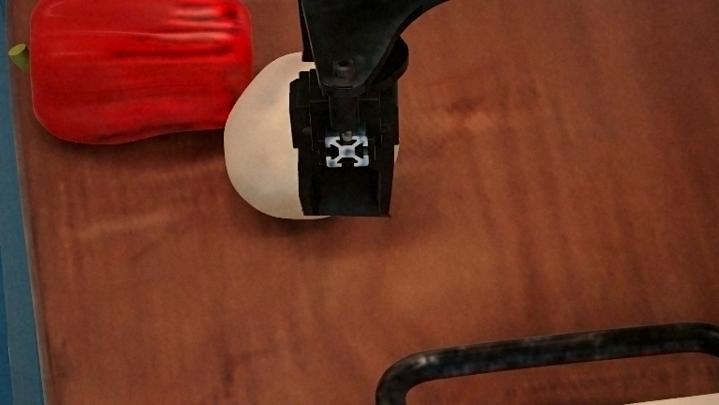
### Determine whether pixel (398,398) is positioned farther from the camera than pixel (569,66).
No.

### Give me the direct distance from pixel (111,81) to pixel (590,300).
159 mm.

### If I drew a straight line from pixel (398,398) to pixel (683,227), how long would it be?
136 mm.

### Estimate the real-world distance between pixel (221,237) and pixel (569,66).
129 mm.

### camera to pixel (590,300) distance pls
824 mm.

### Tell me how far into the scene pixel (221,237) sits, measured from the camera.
845 mm.

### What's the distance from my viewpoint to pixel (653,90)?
881 mm.

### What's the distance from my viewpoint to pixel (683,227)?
842 mm.

